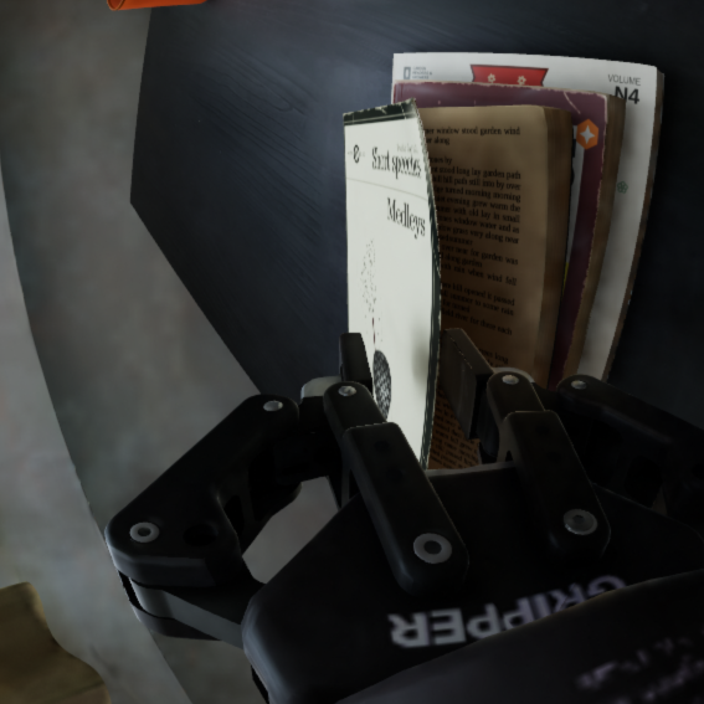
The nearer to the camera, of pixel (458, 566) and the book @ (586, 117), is pixel (458, 566).
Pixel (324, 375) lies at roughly 14 inches from the camera.
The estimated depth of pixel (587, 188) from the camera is 6 inches.
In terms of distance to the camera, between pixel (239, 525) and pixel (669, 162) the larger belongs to pixel (669, 162).
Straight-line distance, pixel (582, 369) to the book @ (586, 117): 4 inches.
